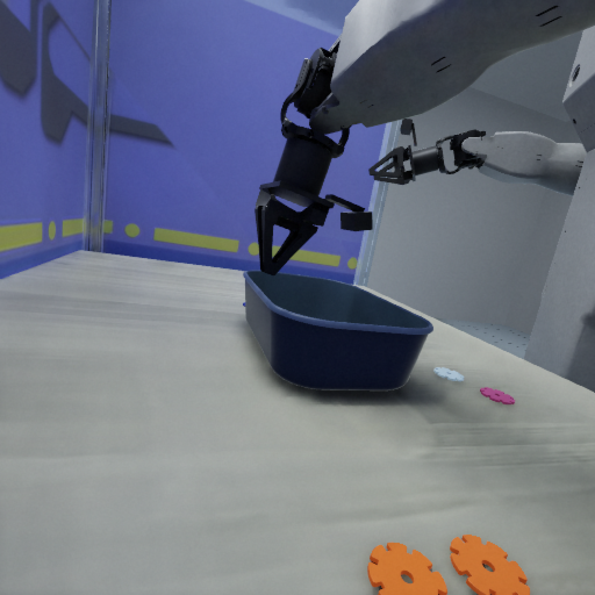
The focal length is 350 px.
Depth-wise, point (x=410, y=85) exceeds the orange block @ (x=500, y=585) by 0.162 m.
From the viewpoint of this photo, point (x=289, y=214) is 0.398 m away.
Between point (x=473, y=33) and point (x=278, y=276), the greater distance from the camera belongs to point (x=278, y=276).
